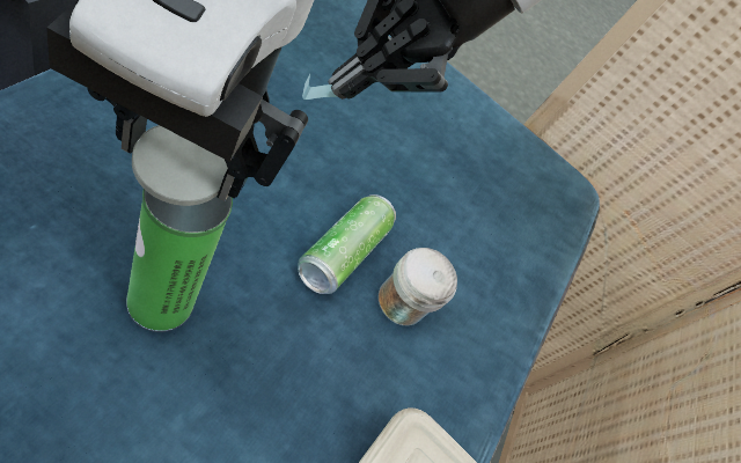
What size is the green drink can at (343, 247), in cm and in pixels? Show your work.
Actual size: about 15.1 cm
Edge pixels: (306, 285), (389, 202)
Size in the image = sqrt((389 - 306)^2 + (285 - 202)^2) = 117 px
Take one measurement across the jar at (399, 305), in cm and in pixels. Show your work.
Actual size: about 6.2 cm
Edge pixels: (381, 285), (415, 323)
Size in the image = sqrt((415 - 381)^2 + (323 - 285)^2) = 51 px
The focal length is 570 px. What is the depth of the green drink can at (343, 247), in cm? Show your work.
Depth = focal length * actual size / size in the image = 570 * 15.1 / 117 = 73.6 cm
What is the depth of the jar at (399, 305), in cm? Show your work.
Depth = focal length * actual size / size in the image = 570 * 6.2 / 51 = 69.3 cm
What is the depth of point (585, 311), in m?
1.288
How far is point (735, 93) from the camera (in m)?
0.868
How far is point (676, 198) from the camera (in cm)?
101.5
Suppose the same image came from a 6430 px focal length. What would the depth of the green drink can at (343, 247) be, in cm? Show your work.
Depth = focal length * actual size / size in the image = 6430 * 15.1 / 117 = 829.9 cm
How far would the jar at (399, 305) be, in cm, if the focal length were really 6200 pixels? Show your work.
Depth = focal length * actual size / size in the image = 6200 * 6.2 / 51 = 753.7 cm
